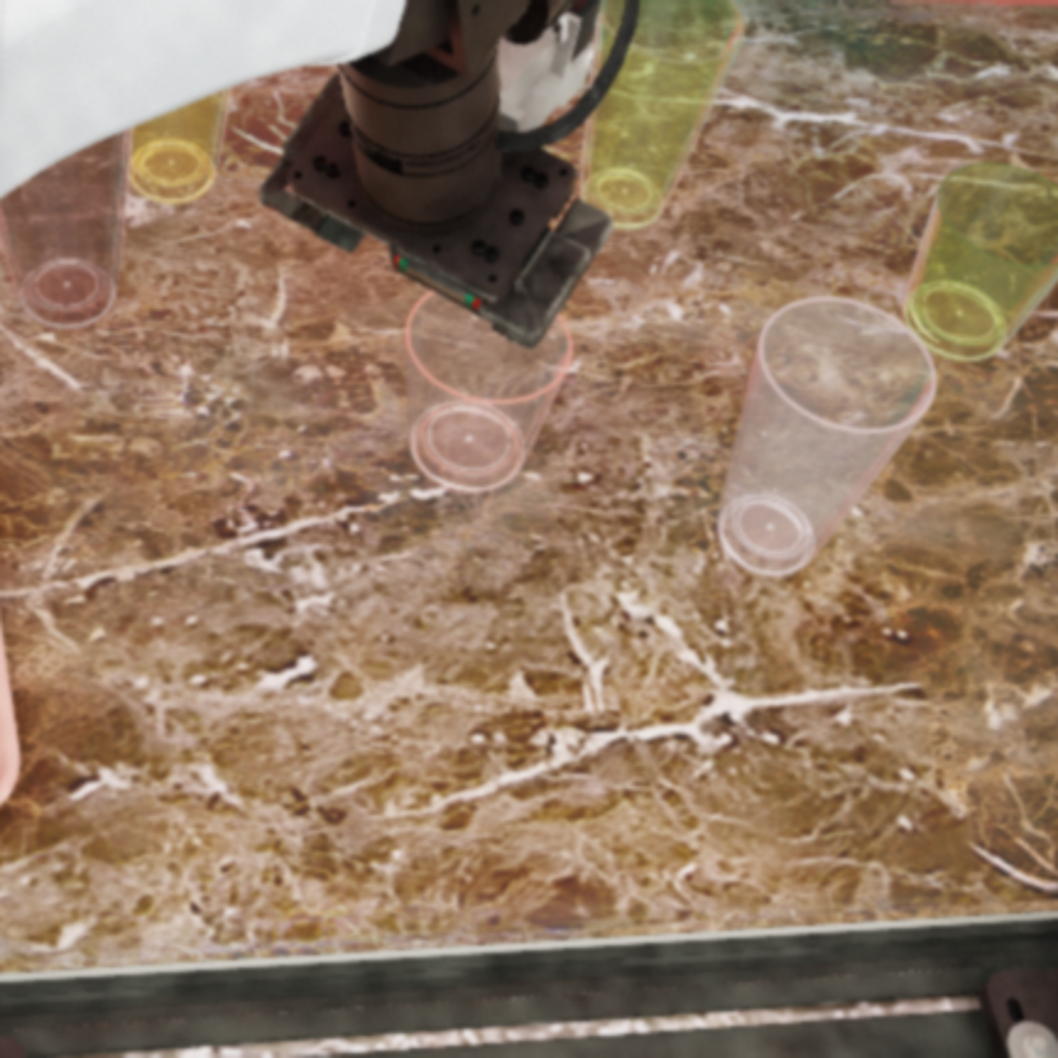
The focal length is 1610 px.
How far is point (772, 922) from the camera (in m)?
0.727
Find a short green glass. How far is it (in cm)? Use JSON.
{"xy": [1022, 221], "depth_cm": 93.9}
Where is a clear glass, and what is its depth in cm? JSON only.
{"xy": [863, 373], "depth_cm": 79.0}
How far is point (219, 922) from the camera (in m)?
0.697
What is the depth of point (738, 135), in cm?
105.2
